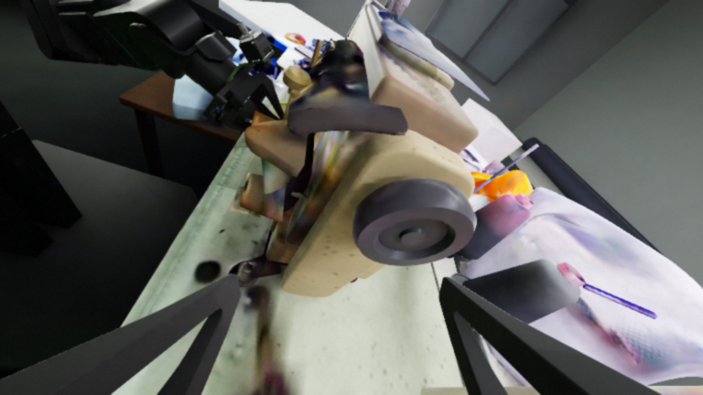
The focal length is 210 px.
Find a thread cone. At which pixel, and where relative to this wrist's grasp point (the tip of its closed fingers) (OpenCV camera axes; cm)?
(492,230), offset (25.1, 1.5, 26.5)

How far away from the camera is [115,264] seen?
0.651m

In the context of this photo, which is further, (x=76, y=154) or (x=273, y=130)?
(x=76, y=154)

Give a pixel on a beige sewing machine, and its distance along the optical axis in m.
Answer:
(383, 99), 0.149 m

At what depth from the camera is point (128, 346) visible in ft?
0.177

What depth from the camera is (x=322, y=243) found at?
238 millimetres

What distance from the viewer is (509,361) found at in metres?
0.062

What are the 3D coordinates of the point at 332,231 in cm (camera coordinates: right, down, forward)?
(-1.9, 3.6, 22.0)

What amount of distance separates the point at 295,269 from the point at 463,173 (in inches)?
9.34

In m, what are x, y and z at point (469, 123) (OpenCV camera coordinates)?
(0.093, -0.058, 0.168)

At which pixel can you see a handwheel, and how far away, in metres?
(397, 225), 0.154 metres

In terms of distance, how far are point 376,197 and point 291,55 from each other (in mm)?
1134

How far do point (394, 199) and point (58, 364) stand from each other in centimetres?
13.1

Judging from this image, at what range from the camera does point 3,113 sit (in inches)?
16.47

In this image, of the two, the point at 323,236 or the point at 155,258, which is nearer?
the point at 323,236

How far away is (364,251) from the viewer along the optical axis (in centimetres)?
17.1

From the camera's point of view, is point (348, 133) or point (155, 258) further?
point (155, 258)

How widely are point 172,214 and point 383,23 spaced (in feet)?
3.128

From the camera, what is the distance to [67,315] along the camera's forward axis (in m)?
0.550

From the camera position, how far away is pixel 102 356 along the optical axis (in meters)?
0.050
